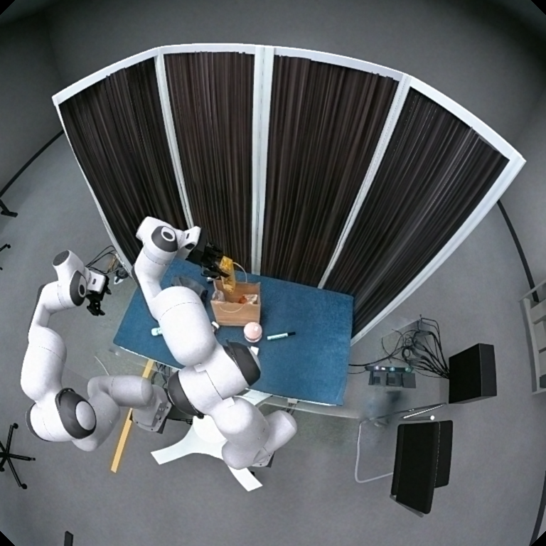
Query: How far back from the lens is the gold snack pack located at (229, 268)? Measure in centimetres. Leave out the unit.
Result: 87
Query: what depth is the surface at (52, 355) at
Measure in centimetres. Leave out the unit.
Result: 42
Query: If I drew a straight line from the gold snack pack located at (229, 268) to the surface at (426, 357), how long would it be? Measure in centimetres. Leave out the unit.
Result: 193
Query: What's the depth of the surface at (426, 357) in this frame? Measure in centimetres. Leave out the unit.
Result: 187
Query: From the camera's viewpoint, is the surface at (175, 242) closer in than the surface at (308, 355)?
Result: yes
